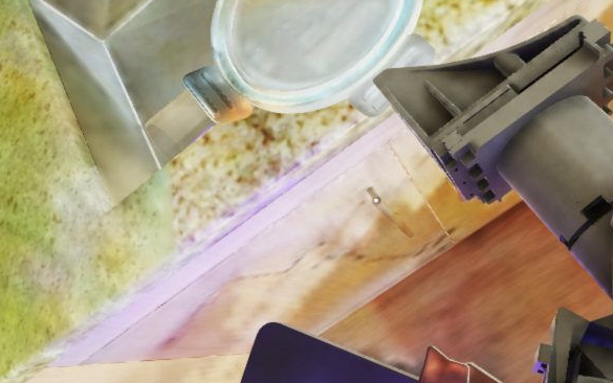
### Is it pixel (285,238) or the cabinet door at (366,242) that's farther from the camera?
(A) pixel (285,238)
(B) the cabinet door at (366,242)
(B)

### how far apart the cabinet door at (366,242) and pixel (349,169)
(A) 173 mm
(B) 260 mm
(B)

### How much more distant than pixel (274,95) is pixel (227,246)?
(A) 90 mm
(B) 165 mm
(B)

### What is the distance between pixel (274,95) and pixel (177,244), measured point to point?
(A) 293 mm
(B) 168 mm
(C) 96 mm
(B)

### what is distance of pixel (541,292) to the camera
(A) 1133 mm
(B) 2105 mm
(A)

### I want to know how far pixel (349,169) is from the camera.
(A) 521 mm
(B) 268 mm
(A)

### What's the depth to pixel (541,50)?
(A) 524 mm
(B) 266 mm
(B)

